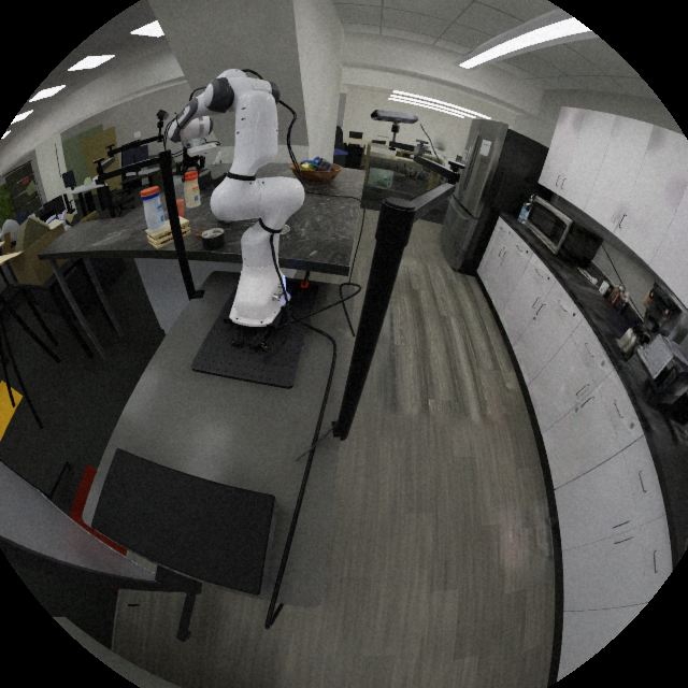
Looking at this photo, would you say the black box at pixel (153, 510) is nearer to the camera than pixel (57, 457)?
Yes.
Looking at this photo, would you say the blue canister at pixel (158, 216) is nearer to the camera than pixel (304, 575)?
No.
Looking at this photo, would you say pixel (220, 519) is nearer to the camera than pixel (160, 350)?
Yes.
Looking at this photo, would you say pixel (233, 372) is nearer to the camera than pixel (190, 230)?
Yes.
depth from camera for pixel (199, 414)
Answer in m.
Estimated at 0.616 m.
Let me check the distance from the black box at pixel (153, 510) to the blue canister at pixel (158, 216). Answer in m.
roughly 0.944 m
